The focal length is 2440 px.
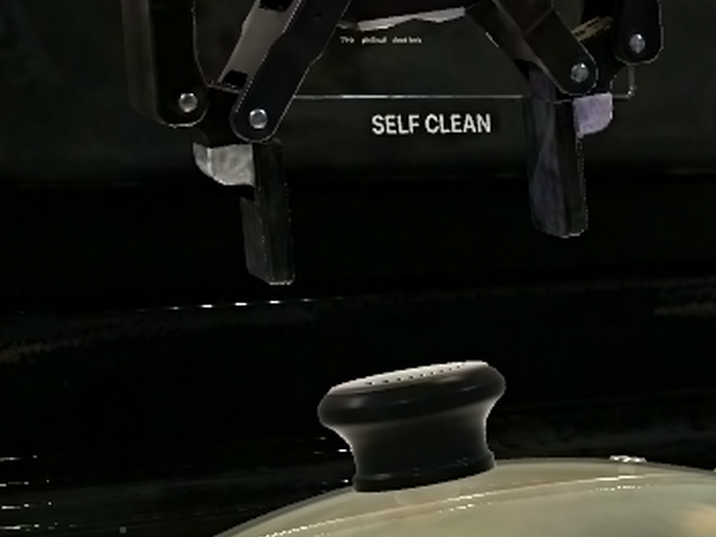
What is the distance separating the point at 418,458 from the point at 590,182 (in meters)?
0.55

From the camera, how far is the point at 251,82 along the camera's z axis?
622 millimetres

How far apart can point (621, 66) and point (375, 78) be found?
17.23 inches

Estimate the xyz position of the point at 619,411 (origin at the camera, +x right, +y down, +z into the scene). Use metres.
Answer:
(0.129, 0.071, 1.204)

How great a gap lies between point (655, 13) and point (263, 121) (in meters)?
0.12

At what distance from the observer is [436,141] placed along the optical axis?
110.9cm

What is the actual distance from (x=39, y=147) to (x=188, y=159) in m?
0.07

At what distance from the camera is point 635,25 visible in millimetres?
657

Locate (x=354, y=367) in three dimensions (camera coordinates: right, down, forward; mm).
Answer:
(-1, 46, 1146)

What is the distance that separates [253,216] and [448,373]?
66 millimetres

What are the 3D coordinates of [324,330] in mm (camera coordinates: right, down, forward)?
(-16, 29, 1137)

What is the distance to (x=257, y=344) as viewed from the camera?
111.9 cm

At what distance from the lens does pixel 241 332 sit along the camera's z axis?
3.656 ft

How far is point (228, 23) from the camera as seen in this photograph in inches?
41.74

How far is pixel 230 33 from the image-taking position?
106.0cm

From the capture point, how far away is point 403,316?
1158 mm

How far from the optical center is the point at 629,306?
1226 millimetres
